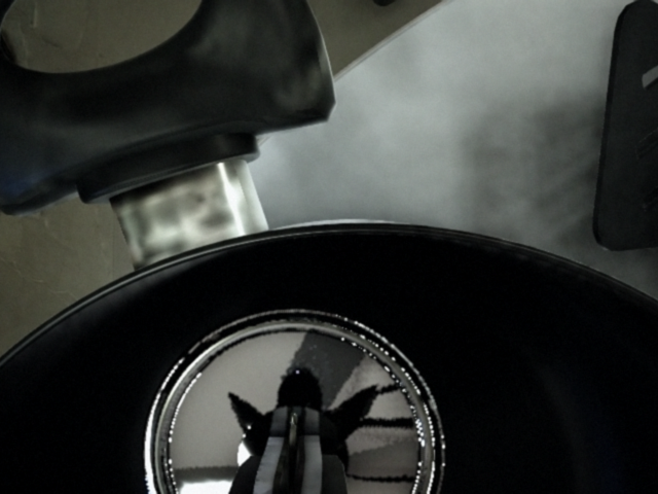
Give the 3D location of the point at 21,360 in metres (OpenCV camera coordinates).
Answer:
(-0.071, 0.026, 0.115)

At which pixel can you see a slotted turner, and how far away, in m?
[655, 36], 0.158 m

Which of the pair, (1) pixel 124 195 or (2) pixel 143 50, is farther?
(2) pixel 143 50

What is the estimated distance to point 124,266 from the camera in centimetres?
95.2

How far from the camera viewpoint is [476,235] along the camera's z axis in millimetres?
104

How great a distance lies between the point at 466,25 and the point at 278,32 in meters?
0.129

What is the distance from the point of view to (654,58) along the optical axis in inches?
6.29

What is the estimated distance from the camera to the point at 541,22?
0.203m

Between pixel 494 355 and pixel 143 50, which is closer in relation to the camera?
pixel 494 355

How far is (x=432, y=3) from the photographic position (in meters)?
0.901

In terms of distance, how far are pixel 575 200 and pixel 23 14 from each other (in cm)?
105.2

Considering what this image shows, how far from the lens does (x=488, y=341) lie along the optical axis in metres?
0.210

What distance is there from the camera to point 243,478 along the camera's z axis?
0.141 m

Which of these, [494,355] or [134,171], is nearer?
[134,171]

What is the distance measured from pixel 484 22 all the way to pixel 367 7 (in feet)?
2.551

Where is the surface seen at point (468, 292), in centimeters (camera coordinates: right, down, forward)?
(5.6, 1.8, 20.6)

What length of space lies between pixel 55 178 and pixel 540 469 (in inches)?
8.37

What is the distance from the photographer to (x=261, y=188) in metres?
0.210
